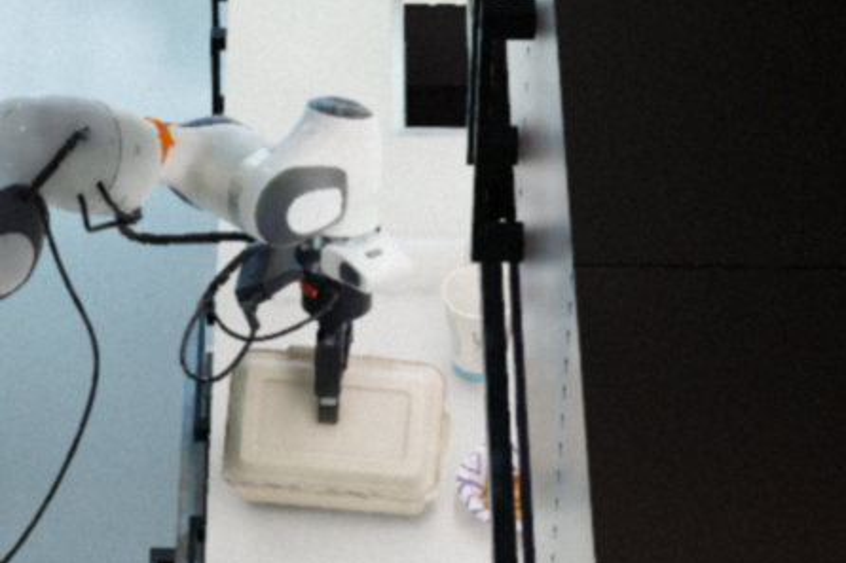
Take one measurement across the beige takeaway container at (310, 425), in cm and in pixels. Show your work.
Real size ≈ 25.4 cm
Edge pixels: (225, 418), (451, 438)
Apparent size = √((451 − 225)² + (438 − 418)²) = 227 px
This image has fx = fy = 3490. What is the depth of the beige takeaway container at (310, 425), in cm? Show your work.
Depth = focal length × real size ÷ apparent size = 3490 × 25.4 ÷ 227 = 390.5 cm
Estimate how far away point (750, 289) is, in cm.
197.8
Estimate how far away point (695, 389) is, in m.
1.914
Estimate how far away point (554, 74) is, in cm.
215.4
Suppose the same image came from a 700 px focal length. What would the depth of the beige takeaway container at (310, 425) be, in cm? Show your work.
Depth = focal length × real size ÷ apparent size = 700 × 25.4 ÷ 227 = 78.3 cm
